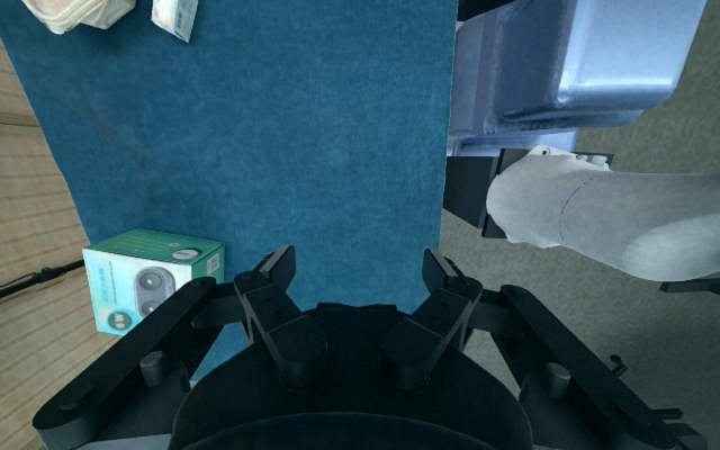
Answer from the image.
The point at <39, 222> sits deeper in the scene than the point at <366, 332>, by 66.2 cm.
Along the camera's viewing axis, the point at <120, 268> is 34.7 cm out.
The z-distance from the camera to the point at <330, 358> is 6.1 cm.
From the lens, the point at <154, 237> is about 40.4 cm away.
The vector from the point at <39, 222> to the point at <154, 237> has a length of 76.5 cm.
